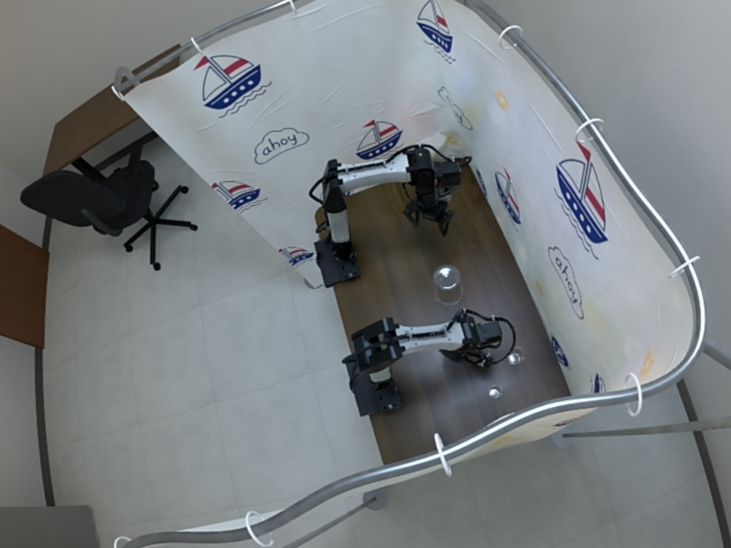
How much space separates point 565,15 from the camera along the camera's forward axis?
156.9 centimetres

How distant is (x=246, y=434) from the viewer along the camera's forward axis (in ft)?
6.942

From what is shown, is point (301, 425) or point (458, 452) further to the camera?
point (301, 425)

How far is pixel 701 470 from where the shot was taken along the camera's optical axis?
1.484m

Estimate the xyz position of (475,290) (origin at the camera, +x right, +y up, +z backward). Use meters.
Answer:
(0.355, -0.052, -1.359)

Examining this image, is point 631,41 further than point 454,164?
Yes

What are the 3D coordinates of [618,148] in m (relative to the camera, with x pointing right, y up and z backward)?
(1.135, 0.578, -1.654)

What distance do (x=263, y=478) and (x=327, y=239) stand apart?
52.44 inches

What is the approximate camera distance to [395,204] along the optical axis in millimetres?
1547

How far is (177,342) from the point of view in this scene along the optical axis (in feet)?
7.953

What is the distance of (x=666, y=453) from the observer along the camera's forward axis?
1.575 meters

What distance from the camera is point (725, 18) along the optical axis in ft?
2.407

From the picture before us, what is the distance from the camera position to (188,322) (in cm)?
245.6

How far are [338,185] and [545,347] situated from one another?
31.14 inches

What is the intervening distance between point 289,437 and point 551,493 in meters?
1.315

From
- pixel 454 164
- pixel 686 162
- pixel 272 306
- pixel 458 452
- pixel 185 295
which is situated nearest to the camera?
pixel 458 452

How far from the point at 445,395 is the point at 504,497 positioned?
88.7 cm
